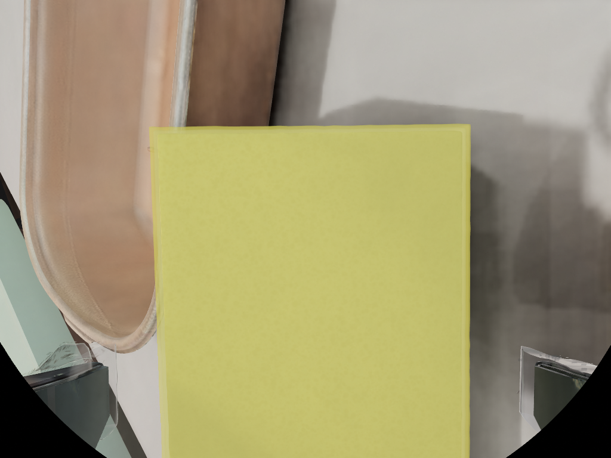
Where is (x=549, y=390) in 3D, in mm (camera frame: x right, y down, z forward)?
(46, 30, 111)

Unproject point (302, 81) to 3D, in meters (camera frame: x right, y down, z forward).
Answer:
(-0.001, -0.048, 0.192)

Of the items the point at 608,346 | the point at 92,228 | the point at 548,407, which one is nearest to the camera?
the point at 548,407

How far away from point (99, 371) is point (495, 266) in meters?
0.097

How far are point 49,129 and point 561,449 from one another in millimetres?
251

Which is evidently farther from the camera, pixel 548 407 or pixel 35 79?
pixel 35 79

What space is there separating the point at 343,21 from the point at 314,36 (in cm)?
1.3

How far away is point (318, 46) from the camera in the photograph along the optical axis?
186mm

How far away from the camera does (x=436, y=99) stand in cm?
15.7

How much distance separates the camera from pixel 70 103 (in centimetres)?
23.7

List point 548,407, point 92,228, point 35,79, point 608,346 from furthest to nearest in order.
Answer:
point 92,228, point 35,79, point 608,346, point 548,407

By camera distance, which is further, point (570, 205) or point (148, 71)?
point (148, 71)

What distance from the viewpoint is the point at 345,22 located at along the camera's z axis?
0.177 m

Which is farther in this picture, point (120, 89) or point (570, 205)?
point (120, 89)

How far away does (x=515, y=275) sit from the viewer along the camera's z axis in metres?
0.145

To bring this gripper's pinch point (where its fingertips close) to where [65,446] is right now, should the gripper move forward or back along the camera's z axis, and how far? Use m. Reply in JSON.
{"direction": "back", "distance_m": 0.104}

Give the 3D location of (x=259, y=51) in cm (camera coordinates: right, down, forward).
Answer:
(-1.4, -5.5, 18.3)

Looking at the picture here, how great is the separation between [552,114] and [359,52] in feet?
0.203

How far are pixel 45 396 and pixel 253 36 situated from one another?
0.124m

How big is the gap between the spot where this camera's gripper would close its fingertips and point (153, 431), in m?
0.188

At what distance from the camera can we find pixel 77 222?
24.9 cm

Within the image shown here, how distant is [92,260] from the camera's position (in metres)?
0.242

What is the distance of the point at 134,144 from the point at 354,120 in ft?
0.387

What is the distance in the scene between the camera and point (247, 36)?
177 millimetres

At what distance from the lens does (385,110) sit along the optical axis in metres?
0.169

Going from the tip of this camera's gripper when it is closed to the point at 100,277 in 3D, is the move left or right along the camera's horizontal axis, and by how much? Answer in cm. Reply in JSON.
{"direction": "left", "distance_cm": 8.4}

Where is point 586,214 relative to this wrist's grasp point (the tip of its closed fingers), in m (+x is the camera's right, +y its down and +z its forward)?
(0.061, -0.038, 0.012)
